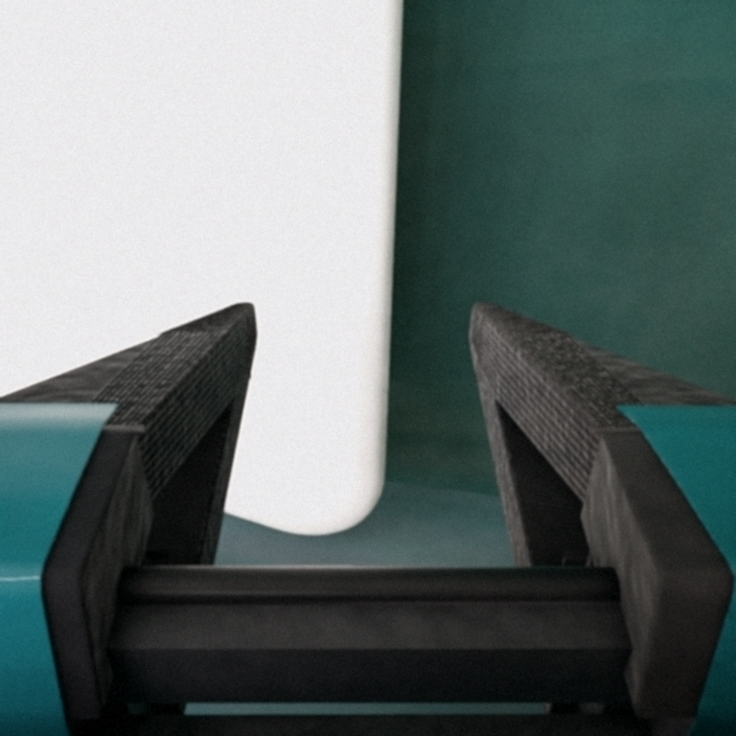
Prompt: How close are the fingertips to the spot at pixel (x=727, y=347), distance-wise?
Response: about 10.8 centimeters

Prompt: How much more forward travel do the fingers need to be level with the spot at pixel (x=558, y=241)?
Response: about 5.7 centimeters

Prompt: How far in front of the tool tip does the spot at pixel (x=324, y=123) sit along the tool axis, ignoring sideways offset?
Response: about 7.8 centimeters

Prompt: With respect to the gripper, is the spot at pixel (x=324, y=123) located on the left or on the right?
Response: left

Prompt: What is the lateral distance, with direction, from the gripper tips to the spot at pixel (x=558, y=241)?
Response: right by 5.0 centimeters

